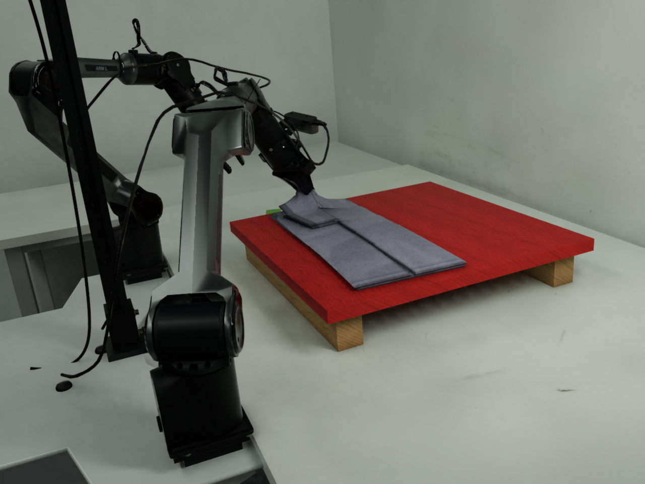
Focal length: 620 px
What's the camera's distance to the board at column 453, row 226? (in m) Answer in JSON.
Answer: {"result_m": 1.092}
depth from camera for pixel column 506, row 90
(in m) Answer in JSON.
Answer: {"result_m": 1.414}
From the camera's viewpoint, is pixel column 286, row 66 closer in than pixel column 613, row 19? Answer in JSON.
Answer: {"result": false}
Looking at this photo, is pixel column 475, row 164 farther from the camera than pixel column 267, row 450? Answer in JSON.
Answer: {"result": true}
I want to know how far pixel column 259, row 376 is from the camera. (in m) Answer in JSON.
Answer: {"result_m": 0.823}
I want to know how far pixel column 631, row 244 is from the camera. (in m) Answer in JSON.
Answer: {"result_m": 1.151}
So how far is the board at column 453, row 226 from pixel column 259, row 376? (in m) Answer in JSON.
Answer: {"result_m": 0.460}
